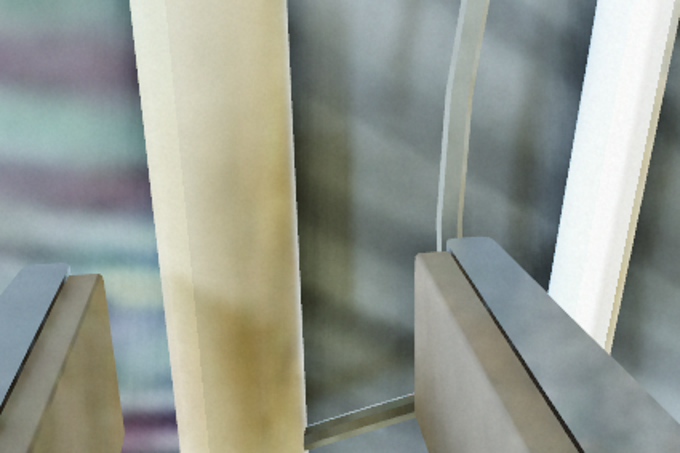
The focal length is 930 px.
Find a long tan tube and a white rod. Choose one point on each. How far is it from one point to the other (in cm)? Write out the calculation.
Long tan tube: at (202, 173), depth ≈ 8.8 cm
White rod: at (621, 119), depth ≈ 9.3 cm
Offset across the image ≈ 4.2 cm
Depth offset = 9.3 − 8.8 = 0.5 cm
Distance = √(offset across the image² + depth offset²) = √(4.2² + 0.5²) = 4.2 cm
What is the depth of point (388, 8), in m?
0.10
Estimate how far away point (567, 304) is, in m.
0.10
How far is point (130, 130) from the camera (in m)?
0.10
